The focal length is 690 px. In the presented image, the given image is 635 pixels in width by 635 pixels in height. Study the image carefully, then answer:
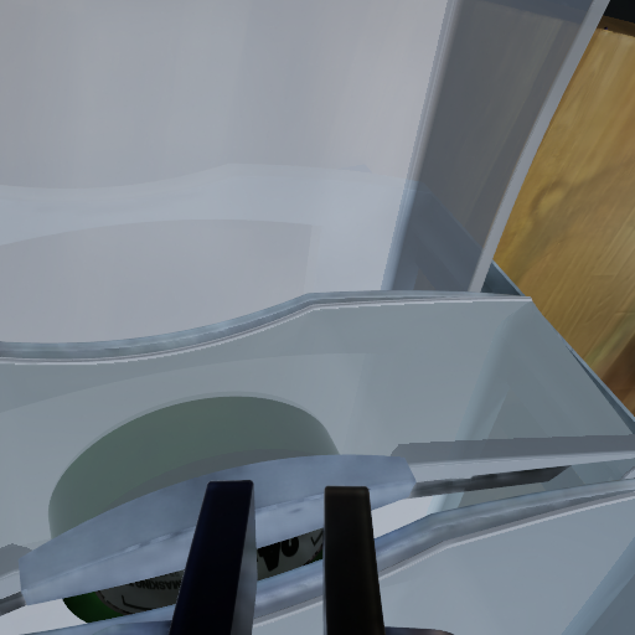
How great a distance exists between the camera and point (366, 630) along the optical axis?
0.270ft

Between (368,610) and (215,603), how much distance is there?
19 mm

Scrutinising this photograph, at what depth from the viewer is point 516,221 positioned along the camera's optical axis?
434 mm

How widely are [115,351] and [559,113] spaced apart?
301mm

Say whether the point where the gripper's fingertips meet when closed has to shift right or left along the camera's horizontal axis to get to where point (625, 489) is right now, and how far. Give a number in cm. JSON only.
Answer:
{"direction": "right", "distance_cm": 8.3}

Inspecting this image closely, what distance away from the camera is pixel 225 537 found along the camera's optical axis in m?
0.096

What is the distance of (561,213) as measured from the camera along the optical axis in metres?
0.445

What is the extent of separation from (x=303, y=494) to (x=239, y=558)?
5.2 cm

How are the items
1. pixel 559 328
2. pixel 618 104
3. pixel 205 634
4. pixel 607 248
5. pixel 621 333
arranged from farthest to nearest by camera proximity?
pixel 621 333 > pixel 559 328 > pixel 607 248 > pixel 618 104 > pixel 205 634

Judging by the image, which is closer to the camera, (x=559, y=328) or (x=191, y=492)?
(x=191, y=492)

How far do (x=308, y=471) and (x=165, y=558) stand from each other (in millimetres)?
34

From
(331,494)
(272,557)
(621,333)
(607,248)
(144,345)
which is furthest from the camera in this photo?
(621,333)

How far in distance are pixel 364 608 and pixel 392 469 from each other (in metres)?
0.070

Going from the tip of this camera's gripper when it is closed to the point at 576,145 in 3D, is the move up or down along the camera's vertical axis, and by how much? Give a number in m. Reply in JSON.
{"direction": "up", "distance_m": 0.136}

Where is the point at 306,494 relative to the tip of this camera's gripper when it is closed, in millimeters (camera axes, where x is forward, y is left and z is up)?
(31, -3, -1)

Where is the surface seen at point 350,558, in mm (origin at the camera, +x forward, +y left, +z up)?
(93, -4, -32)

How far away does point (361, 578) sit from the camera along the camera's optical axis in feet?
0.295

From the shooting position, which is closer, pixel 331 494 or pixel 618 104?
pixel 331 494

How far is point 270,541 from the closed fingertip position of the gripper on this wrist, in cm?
4.4

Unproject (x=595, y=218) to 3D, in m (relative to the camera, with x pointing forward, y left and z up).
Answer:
(0.461, -0.185, 0.065)

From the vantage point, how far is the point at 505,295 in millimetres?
240

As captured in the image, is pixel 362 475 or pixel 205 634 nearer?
pixel 205 634

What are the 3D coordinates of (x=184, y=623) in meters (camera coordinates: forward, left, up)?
(0.082, 0.016, -0.036)

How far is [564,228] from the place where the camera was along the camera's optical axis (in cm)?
45.6

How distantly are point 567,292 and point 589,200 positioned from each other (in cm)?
8.2

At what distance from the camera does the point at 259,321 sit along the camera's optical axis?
203 millimetres

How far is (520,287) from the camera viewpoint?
48.0cm
